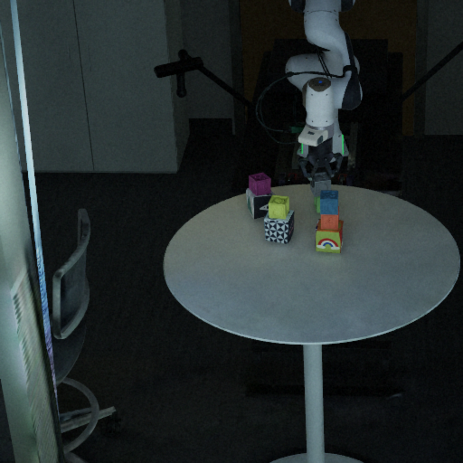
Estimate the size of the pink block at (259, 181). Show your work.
Real size ≈ 7.6 cm
Edges: (259, 172), (259, 195)
Size in the image = 195 − 172 = 23 px
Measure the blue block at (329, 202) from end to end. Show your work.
Real size ≈ 7.6 cm
Edges: (329, 189), (329, 214)
Size in the image = 214 − 189 = 25 px
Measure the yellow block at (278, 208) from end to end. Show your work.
Real size ≈ 7.4 cm
Edges: (278, 195), (278, 218)
Size in the image = 218 − 195 = 23 px
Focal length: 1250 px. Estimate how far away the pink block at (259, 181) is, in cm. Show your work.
Distance from the camera = focal length × real size / size in the image = 1250 × 7.6 / 23 = 413.0 cm
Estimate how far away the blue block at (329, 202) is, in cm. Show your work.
Distance from the camera = focal length × real size / size in the image = 1250 × 7.6 / 25 = 380.0 cm
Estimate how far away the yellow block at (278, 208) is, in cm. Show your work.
Distance from the camera = focal length × real size / size in the image = 1250 × 7.4 / 23 = 402.2 cm
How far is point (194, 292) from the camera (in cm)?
374.0
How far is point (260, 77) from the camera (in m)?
5.212
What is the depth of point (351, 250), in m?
3.896
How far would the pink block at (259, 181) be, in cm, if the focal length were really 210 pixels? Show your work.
Distance from the camera = focal length × real size / size in the image = 210 × 7.6 / 23 = 69.4 cm
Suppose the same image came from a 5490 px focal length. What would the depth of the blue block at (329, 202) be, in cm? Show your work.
Distance from the camera = focal length × real size / size in the image = 5490 × 7.6 / 25 = 1669.0 cm
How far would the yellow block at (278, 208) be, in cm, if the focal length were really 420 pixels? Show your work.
Distance from the camera = focal length × real size / size in the image = 420 × 7.4 / 23 = 135.1 cm
